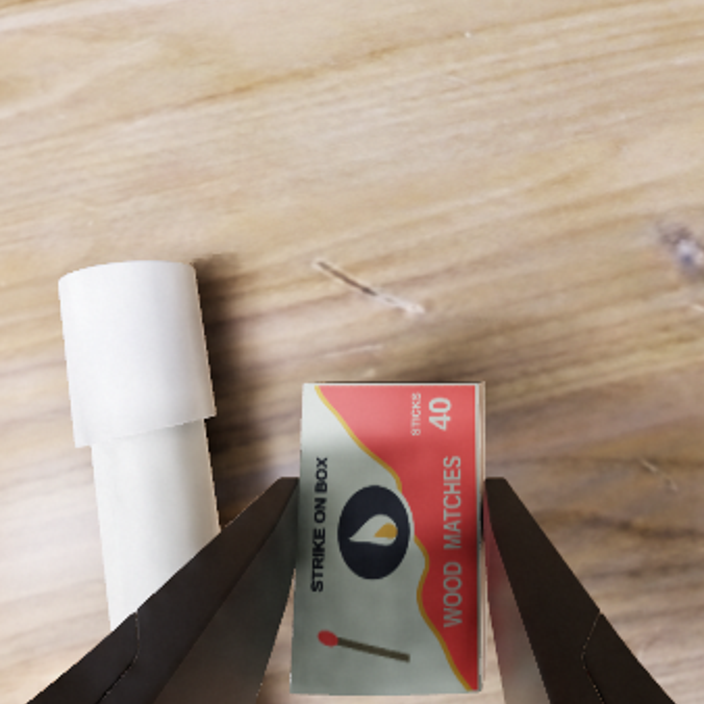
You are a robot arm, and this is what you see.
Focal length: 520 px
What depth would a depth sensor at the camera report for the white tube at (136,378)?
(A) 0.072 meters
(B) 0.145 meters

(B) 0.145 meters

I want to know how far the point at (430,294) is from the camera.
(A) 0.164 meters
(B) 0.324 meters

(A) 0.164 meters

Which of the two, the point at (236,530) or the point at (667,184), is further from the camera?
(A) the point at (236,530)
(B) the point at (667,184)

(B) the point at (667,184)

